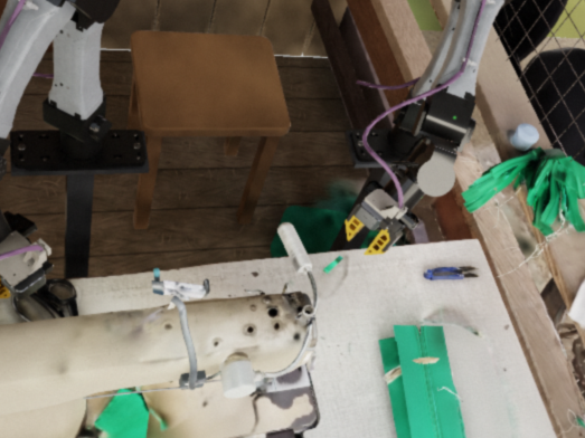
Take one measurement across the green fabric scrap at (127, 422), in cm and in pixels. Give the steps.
True span ≈ 6.8 cm
Opposite edges: (95, 427), (147, 420)
Span in pixels = √((147 - 95)² + (427 - 420)²) = 52 px
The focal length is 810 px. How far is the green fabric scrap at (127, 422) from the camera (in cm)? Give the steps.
Distance = focal length × true span / span in pixels = 810 × 6.8 / 52 = 105.9 cm
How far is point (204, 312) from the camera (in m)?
1.022
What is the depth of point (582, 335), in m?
1.425
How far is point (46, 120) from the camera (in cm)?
121.2
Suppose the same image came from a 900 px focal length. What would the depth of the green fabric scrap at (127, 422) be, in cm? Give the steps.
Distance = focal length × true span / span in pixels = 900 × 6.8 / 52 = 117.7 cm
